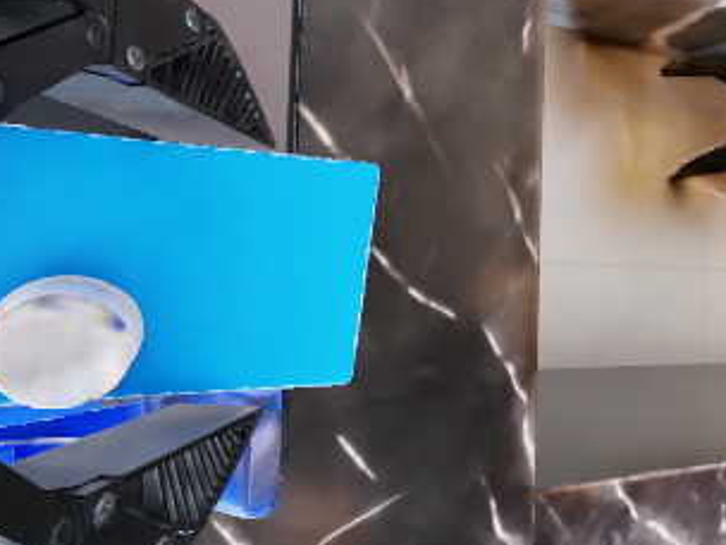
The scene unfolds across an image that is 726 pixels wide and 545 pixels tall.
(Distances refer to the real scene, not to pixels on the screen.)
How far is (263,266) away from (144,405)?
18.1cm

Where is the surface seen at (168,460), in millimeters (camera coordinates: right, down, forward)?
(-40, 40, 145)

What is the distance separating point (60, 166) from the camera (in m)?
0.145

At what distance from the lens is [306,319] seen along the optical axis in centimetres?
17.2

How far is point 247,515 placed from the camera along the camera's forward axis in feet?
0.936

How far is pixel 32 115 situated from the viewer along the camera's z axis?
1.076 feet

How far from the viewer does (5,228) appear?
0.484 feet

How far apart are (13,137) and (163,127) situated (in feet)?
0.115

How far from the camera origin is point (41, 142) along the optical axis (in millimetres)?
143

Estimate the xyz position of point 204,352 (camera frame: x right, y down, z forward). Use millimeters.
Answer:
(-38, 20, 168)

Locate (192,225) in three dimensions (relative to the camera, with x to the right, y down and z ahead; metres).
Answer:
(-0.039, -0.012, 0.156)

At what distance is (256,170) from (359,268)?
1.49 inches

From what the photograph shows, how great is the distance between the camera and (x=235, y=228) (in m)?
0.158

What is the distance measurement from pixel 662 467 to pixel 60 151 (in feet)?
1.994

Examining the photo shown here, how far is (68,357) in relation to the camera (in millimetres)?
148

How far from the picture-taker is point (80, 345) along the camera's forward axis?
0.148 metres
